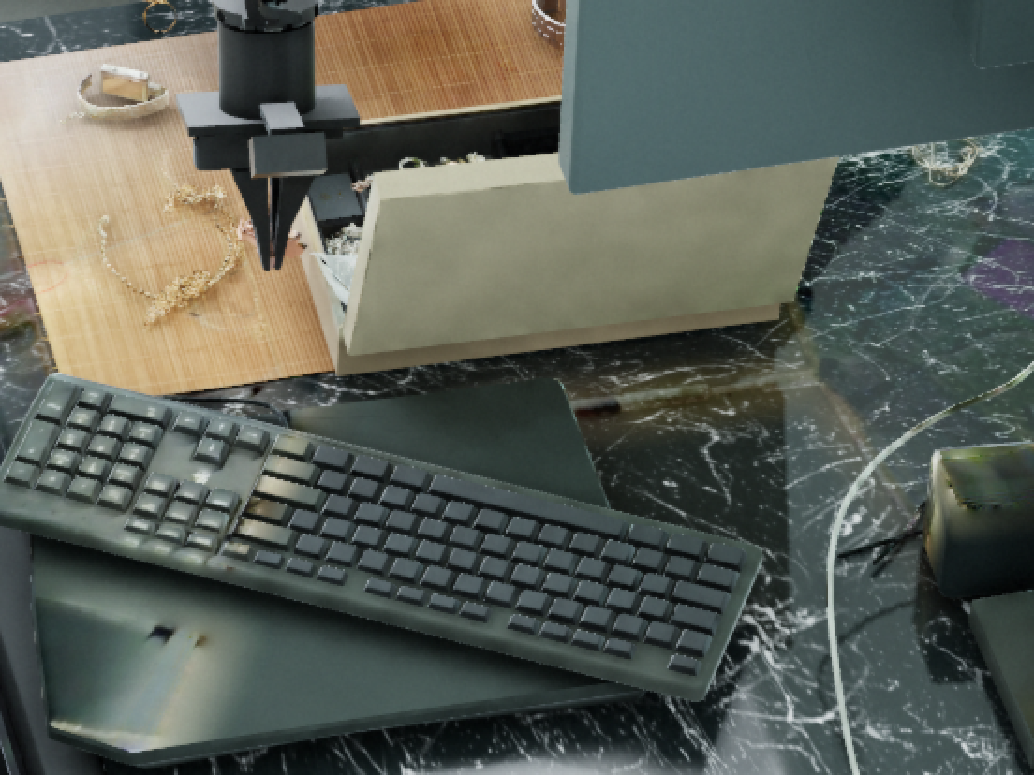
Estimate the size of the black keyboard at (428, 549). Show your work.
Real size ~ 43.7 cm
Opposite edges: (11, 445), (736, 626)
Size in the image = sqrt((736 - 11)**2 + (626 - 445)**2) = 747 px
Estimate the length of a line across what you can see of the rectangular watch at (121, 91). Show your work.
Real size ~ 5.6 cm
Opposite edges: (77, 91), (168, 91)
Size in the image = 168 - 77 = 91 px
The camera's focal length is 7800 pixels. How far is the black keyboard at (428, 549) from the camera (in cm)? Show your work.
Depth = focal length * real size / size in the image = 7800 * 43.7 / 747 = 456.3 cm
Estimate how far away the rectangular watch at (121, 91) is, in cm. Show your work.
Depth = focal length * real size / size in the image = 7800 * 5.6 / 91 = 480.0 cm
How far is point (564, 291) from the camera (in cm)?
457.3
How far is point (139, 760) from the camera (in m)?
4.396
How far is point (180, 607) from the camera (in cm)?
447.1
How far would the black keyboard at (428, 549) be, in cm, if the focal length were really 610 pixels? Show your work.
Depth = focal length * real size / size in the image = 610 * 43.7 / 747 = 35.7 cm
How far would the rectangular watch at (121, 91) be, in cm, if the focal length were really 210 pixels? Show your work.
Depth = focal length * real size / size in the image = 210 * 5.6 / 91 = 12.9 cm
